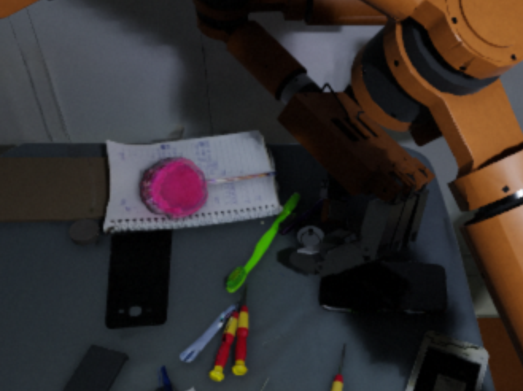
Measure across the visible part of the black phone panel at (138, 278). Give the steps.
True size ~ 7.4 cm
Opposite edges: (108, 276), (169, 280)
Apparent size = sqrt((169 - 108)**2 + (280 - 276)**2) = 61 px
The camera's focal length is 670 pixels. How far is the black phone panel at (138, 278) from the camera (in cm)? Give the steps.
Distance from the camera = focal length * true size / apparent size = 670 * 7.4 / 61 = 81.3 cm
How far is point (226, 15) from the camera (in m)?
0.763
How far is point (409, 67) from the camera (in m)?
0.368
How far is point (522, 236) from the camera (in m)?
0.352
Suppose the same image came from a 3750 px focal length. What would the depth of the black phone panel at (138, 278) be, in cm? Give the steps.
Distance from the camera = focal length * true size / apparent size = 3750 * 7.4 / 61 = 454.9 cm
